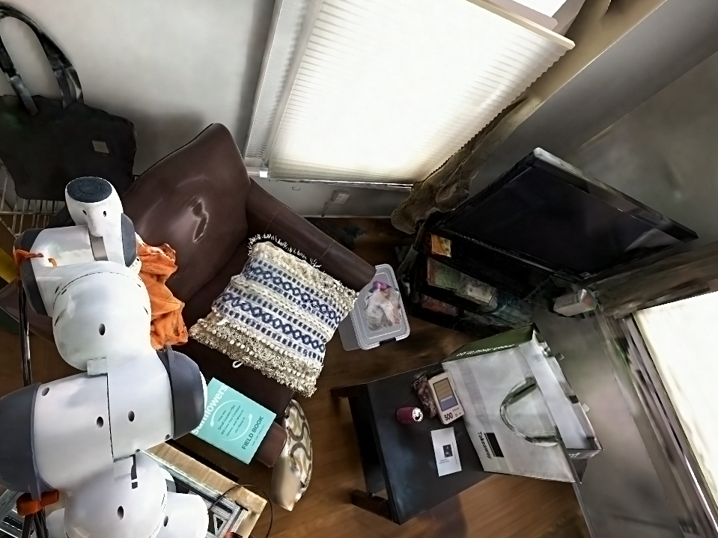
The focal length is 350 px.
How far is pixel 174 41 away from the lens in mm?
1065

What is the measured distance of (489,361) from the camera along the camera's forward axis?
1.55m

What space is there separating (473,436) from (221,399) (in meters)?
1.20

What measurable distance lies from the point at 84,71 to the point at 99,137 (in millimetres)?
223

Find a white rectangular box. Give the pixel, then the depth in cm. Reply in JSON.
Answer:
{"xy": [442, 399], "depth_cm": 165.5}

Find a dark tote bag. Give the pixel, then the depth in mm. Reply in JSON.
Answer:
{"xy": [58, 135], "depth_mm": 1204}

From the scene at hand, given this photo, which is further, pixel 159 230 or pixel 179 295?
pixel 179 295

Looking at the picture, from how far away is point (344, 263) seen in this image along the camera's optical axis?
1505mm

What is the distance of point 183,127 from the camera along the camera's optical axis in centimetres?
138.9

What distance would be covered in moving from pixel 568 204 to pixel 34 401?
6.071 feet

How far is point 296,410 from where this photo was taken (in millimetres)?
1578

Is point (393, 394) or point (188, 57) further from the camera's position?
point (393, 394)

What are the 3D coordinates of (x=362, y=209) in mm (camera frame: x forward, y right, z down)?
(2408, 28, -408)

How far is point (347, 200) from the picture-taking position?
88.30 inches

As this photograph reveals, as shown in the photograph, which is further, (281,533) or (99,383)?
(281,533)

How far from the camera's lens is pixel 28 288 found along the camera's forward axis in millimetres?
503

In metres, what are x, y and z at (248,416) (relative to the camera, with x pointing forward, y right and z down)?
(1.124, -0.349, 0.465)

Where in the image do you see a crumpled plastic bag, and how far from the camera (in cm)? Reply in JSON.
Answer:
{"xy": [377, 306], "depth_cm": 185.0}

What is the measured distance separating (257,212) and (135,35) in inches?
26.15

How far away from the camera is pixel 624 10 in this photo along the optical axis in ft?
3.68
